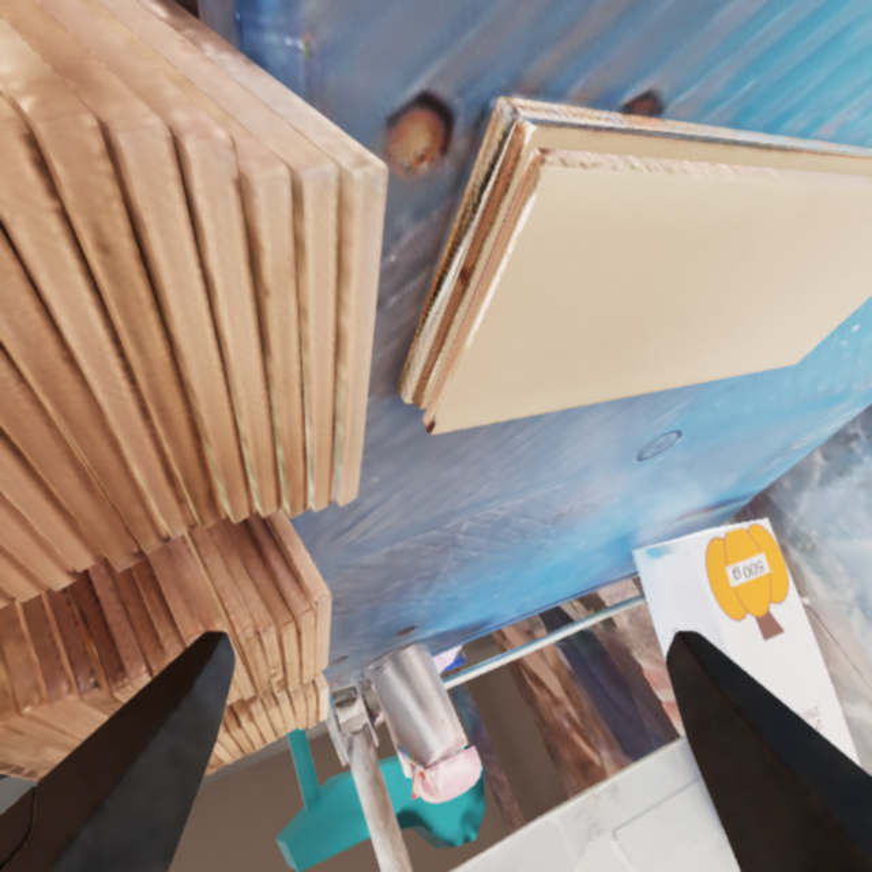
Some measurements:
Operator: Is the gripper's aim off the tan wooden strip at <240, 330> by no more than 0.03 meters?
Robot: No.
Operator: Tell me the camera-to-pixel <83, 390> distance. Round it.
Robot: 0.10 meters.
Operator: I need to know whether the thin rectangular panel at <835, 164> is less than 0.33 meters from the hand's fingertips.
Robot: Yes.
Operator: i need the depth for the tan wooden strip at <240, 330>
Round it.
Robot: 0.10 meters.
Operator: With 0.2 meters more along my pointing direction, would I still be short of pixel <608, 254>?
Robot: No.
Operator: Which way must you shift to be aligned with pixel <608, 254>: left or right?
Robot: Right.
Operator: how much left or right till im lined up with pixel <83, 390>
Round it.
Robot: 0.07 meters to the left.
